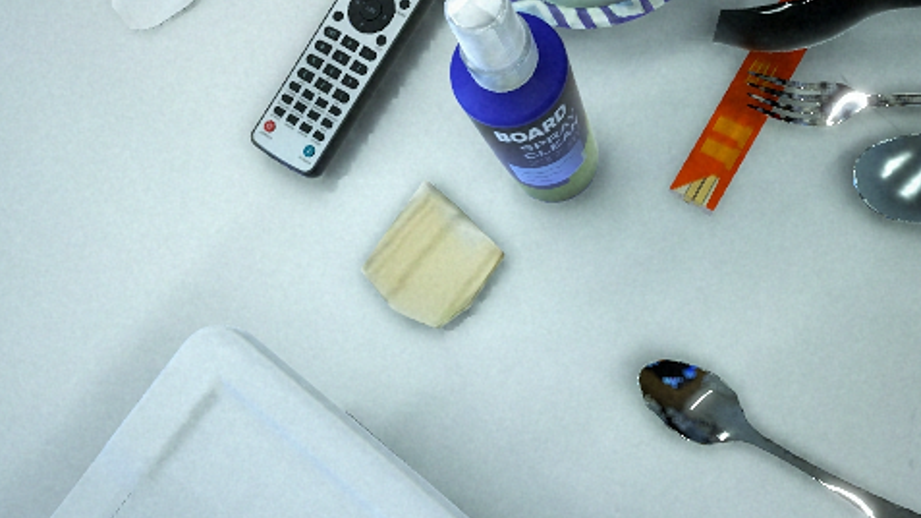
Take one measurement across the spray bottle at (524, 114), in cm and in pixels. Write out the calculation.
Actual size ≈ 4.7 cm
Opposite edges: (482, 137), (577, 88)
Size in the image = √((577 - 482)² + (137 - 88)²) = 107 px
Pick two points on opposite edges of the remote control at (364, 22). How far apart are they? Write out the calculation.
Actual size ≈ 5.0 cm
Opposite edges: (334, 3), (403, 48)
Size in the image = √((403 - 334)² + (48 - 3)²) = 82 px
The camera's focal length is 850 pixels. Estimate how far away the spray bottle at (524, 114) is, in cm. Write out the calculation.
Distance = focal length · actual size / size in the image = 850 · 4.7 / 107 = 37.3 cm
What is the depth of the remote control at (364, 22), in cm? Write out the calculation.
Distance = focal length · actual size / size in the image = 850 · 5.0 / 82 = 51.8 cm
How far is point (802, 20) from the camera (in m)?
0.424
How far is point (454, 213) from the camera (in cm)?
48.6
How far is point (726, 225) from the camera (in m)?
0.462
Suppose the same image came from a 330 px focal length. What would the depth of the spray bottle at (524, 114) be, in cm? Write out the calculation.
Distance = focal length · actual size / size in the image = 330 · 4.7 / 107 = 14.5 cm
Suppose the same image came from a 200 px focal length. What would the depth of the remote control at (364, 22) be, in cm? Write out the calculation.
Distance = focal length · actual size / size in the image = 200 · 5.0 / 82 = 12.2 cm
